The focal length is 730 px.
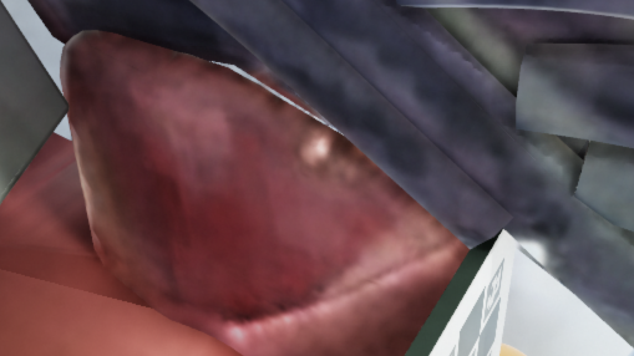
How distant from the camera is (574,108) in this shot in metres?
0.173

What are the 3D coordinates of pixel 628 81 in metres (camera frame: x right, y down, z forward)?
(0.069, -0.021, 0.168)

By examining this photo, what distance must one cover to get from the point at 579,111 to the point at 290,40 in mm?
72

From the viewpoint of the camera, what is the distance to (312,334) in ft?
0.788

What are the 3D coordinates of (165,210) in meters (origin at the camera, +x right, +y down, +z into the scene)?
(-0.050, 0.011, 0.240)

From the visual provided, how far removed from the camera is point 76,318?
0.840 feet

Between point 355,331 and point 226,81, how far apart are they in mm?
88

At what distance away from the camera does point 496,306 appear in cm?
22.9

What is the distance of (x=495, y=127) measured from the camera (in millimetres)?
184

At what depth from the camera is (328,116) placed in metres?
0.200

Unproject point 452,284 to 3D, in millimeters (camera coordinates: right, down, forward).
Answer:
(35, 28, 193)

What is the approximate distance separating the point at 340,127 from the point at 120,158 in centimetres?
8.4

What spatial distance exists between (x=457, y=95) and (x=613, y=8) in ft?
0.127

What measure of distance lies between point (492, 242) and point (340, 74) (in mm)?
64

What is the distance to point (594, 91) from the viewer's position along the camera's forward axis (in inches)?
6.75

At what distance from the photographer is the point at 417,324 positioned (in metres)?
0.226

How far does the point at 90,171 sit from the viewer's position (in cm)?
25.5

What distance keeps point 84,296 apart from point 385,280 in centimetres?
11.6
